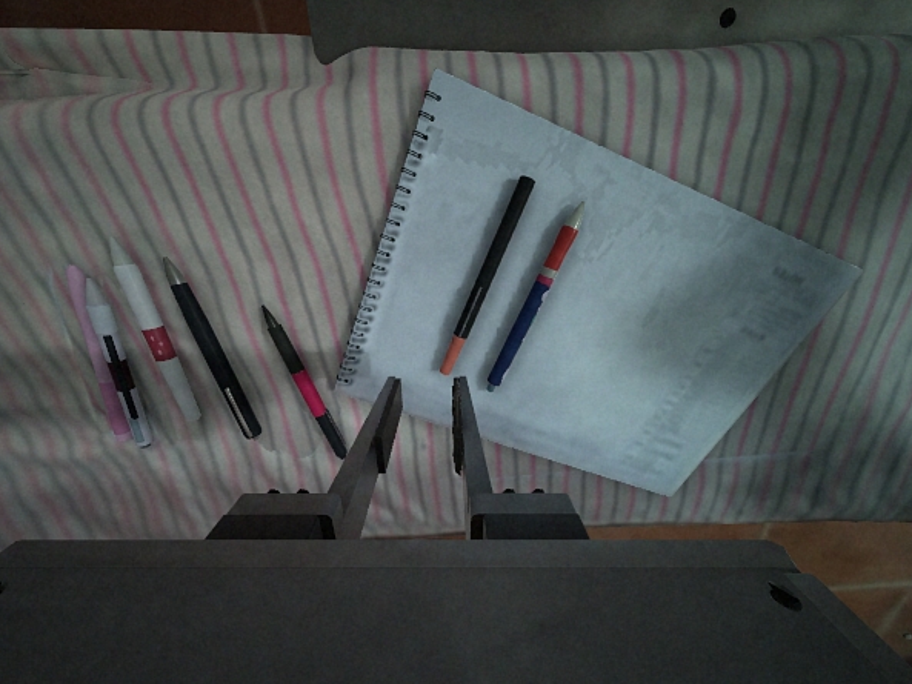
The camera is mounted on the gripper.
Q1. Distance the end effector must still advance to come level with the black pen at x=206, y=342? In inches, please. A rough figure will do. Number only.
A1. 2

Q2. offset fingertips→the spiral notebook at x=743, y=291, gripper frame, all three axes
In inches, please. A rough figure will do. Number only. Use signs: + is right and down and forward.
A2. [8, -2, 2]

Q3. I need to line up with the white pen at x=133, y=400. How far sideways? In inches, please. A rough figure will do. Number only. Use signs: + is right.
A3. -9

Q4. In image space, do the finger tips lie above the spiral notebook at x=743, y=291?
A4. no

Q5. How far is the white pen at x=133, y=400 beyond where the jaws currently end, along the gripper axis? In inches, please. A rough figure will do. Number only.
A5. 2

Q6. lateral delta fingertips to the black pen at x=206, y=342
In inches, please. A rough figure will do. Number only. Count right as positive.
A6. -6

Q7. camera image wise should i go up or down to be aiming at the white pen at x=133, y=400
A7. down

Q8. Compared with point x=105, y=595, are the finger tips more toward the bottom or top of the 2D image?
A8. top

